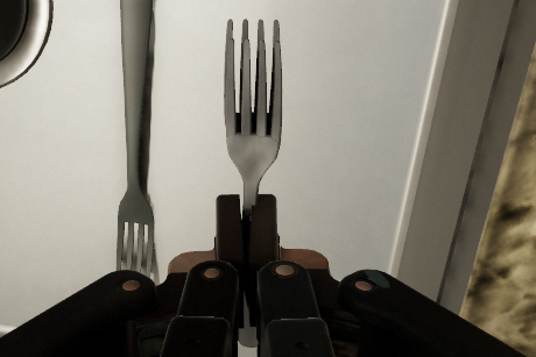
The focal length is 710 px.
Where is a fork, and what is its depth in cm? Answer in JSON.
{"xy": [258, 161], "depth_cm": 19.3}
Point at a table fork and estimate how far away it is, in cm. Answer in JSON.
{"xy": [140, 19], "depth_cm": 36.1}
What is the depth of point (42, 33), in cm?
37.5
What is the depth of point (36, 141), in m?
0.41
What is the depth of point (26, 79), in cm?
38.9
